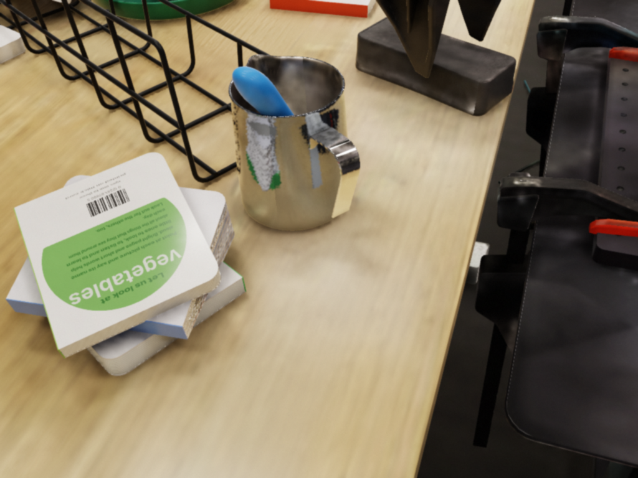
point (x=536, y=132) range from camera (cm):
72
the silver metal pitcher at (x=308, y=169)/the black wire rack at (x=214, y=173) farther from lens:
black wire rack
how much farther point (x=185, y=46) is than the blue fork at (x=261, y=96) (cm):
26
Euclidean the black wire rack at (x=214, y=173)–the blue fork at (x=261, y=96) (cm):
12
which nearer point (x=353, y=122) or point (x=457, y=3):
point (x=353, y=122)
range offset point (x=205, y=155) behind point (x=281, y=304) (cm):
11
